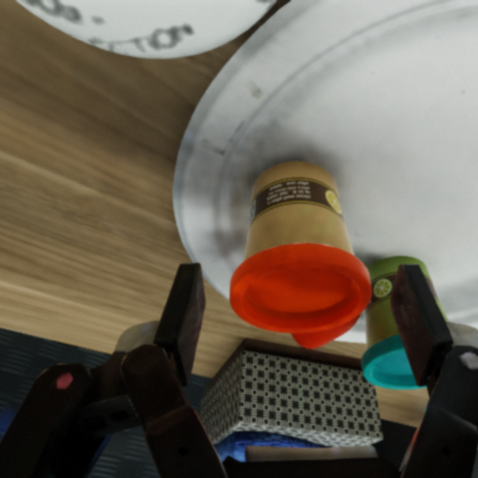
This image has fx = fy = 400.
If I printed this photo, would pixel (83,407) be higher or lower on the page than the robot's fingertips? Lower.
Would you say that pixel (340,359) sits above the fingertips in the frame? No.
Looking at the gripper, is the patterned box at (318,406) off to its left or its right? Right.
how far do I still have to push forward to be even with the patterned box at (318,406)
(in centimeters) 3.3 centimeters.
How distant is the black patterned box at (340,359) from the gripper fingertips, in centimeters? 18.2 centimeters.
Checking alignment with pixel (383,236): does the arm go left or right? Right.
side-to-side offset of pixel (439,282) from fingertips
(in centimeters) 8.7 centimeters right.
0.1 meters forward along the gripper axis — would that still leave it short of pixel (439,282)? No.
